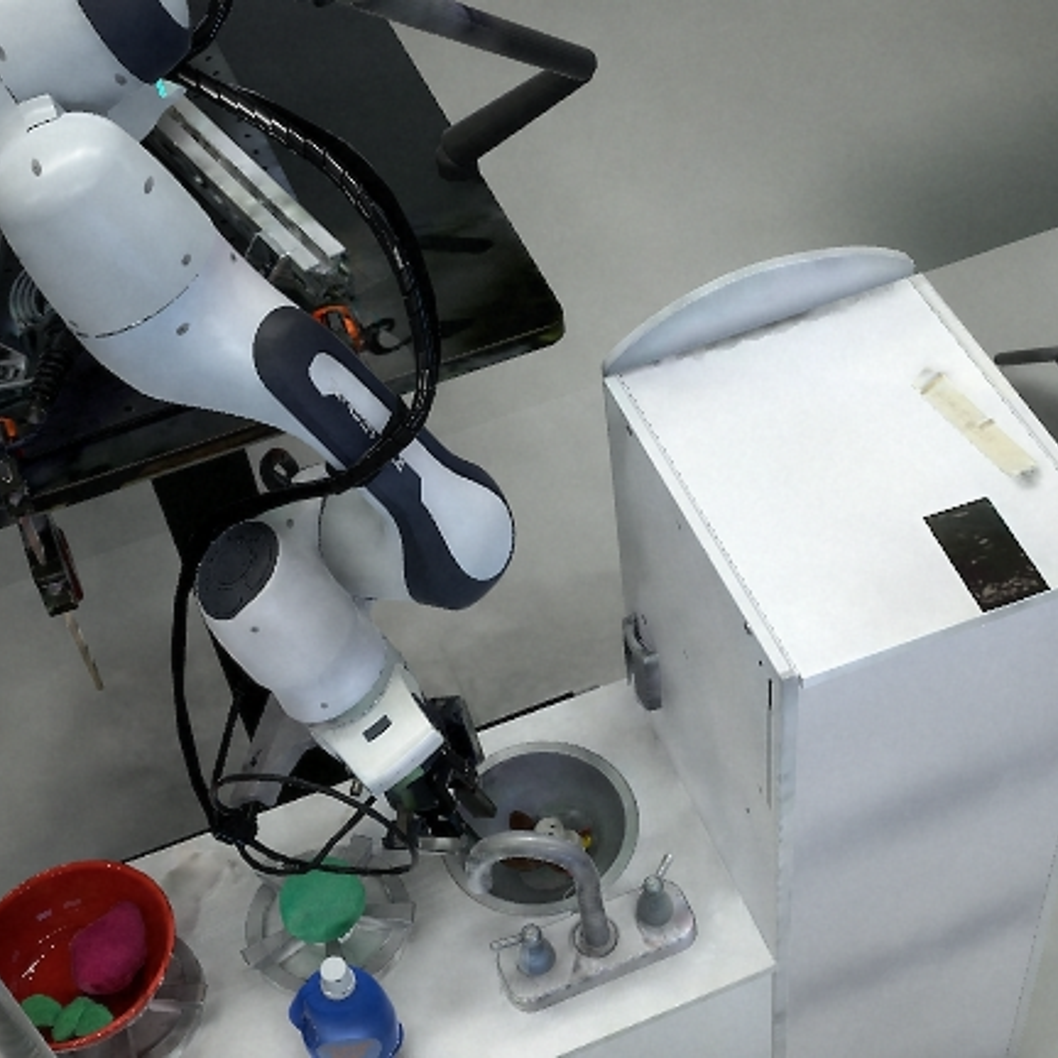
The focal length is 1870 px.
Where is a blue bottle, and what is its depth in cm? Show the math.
Position in the image: (368, 1034)
Endpoints: (289, 1011), (393, 1011)
Size in pixels = 393 - 289 = 104 px
Actual size: about 7.5 cm
Depth = focal length * actual size / size in pixels = 1870 * 7.5 / 104 = 134.9 cm
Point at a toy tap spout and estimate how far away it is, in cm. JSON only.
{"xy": [569, 858], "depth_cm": 134.8}
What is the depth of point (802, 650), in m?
1.17
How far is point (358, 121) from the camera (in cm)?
165.4
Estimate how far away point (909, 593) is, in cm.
119.4
